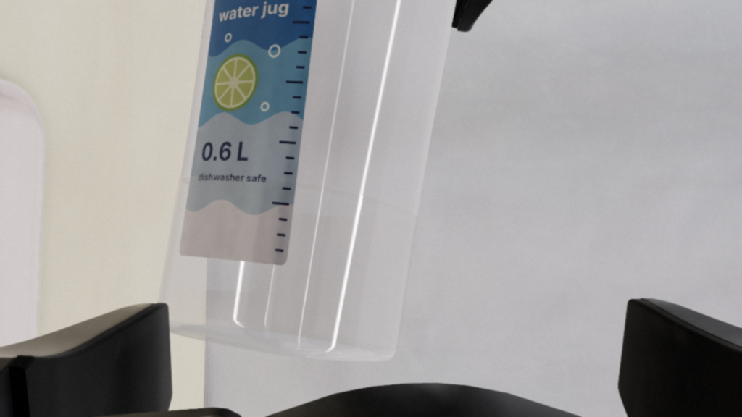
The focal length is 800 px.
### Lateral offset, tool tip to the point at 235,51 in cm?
4.3cm to the left

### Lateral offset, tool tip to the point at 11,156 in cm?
18.0cm to the left

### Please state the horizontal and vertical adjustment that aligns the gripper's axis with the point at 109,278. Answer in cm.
17.0cm to the left, then 9.2cm down

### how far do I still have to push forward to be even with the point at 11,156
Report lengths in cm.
approx. 22.6cm

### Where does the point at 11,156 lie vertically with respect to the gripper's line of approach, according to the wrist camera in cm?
0.2cm up

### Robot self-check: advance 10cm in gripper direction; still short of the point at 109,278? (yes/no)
yes

